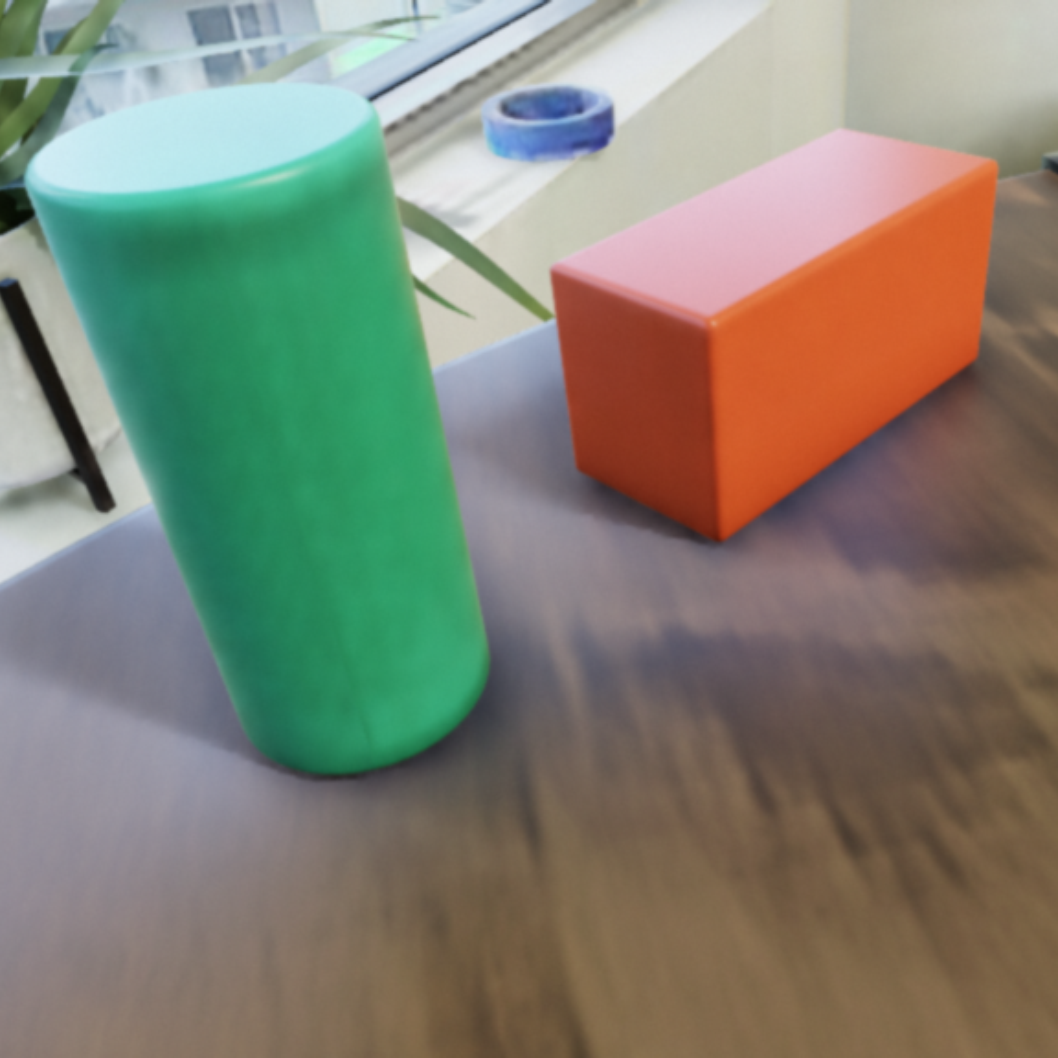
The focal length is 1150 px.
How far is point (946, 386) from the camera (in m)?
0.17
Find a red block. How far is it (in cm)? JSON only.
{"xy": [821, 237], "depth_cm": 14.2}
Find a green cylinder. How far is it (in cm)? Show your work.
Position in the image: (351, 566)
Edge pixels: (180, 95), (438, 741)
Apparent span = √((438 − 180)² + (741 − 95)²) = 696 px
Real span ≈ 6.6 cm
Distance = focal length × real span ÷ apparent span = 1150 × 6.6 ÷ 696 = 10.9 cm
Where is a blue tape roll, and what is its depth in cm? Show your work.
Position in the image: (517, 131)
Edge pixels: (483, 126), (615, 117)
Apparent span = √((615 − 483)² + (126 − 117)²) = 132 px
Real span ≈ 9.8 cm
Distance = focal length × real span ÷ apparent span = 1150 × 9.8 ÷ 132 = 85.4 cm
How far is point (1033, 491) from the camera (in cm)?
15.0
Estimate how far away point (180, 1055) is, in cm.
9.7
